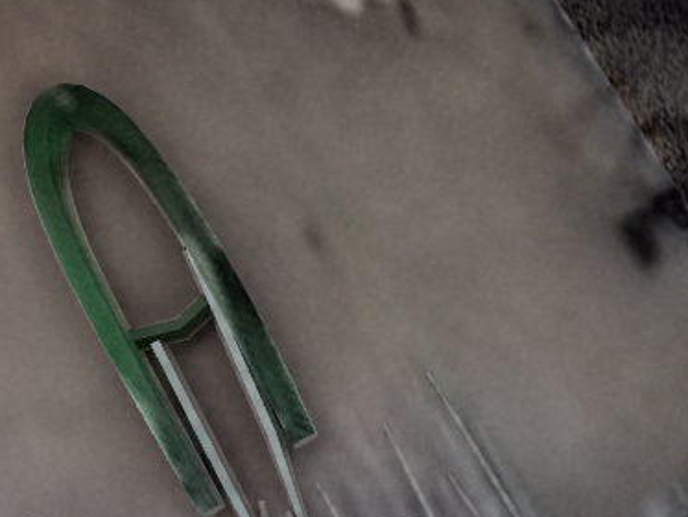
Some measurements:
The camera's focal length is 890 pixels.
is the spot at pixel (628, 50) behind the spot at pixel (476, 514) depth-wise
yes

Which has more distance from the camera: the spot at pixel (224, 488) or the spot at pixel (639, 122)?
the spot at pixel (639, 122)

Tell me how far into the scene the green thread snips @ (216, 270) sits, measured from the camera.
approx. 13.2 centimeters

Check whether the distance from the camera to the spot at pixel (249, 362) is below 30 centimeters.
yes

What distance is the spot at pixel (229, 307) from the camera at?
approx. 13.1 centimeters

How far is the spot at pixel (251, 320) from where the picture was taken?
approx. 13.0 centimeters

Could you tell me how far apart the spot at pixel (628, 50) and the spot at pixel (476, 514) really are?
approx. 7.6 centimeters

